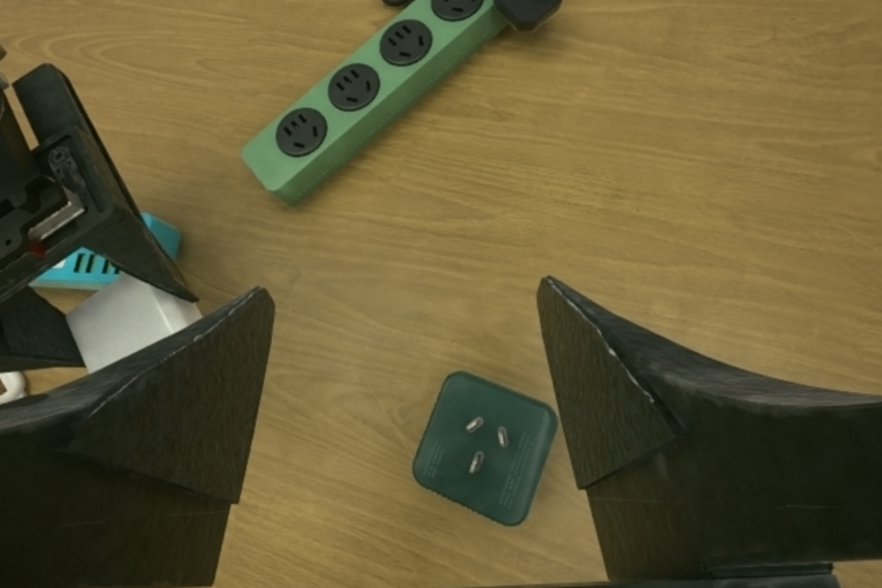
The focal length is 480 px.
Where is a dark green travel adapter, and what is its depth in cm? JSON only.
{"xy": [460, 461], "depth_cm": 22.0}
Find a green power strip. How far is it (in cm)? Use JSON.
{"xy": [322, 135], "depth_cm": 31.0}
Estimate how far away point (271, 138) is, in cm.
32.0
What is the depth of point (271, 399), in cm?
30.4
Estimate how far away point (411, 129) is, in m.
0.335
